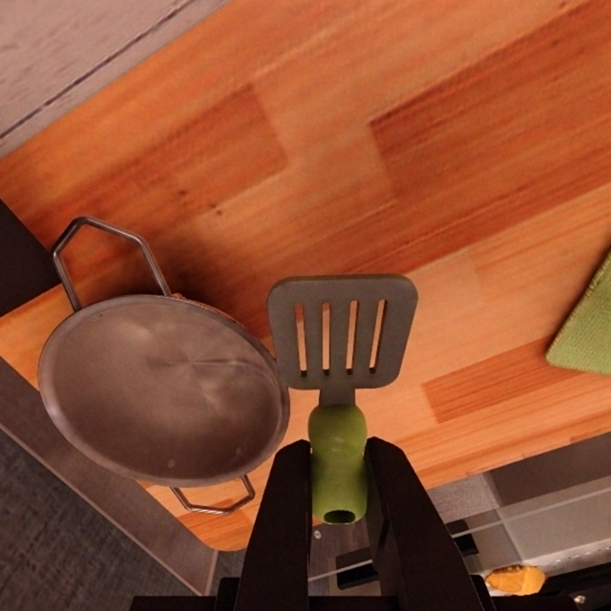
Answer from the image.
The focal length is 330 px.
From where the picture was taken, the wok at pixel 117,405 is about 15.9 cm away.
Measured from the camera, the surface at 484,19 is 10.5 cm away.
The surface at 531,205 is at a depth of 13.0 cm.
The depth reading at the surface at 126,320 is 14.4 cm.
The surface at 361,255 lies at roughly 13.9 cm from the camera.
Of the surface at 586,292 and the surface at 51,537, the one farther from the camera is the surface at 51,537.
